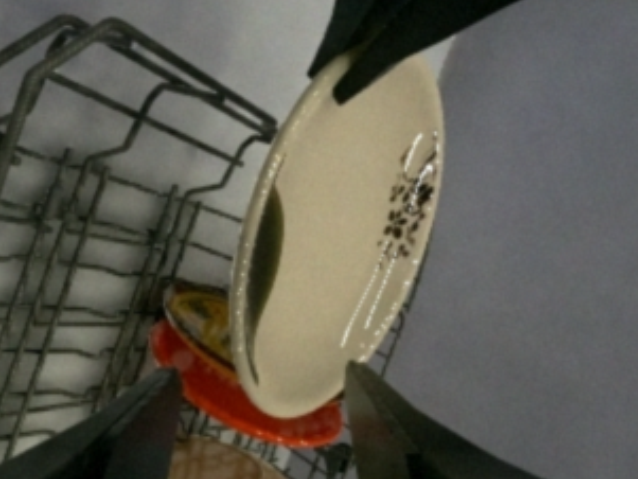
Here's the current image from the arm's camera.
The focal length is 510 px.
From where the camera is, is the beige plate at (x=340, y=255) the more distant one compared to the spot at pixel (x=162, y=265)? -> no
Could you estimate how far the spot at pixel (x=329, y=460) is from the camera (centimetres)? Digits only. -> 55.5
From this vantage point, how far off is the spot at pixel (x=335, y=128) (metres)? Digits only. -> 0.192
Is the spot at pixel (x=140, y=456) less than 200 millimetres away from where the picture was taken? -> yes
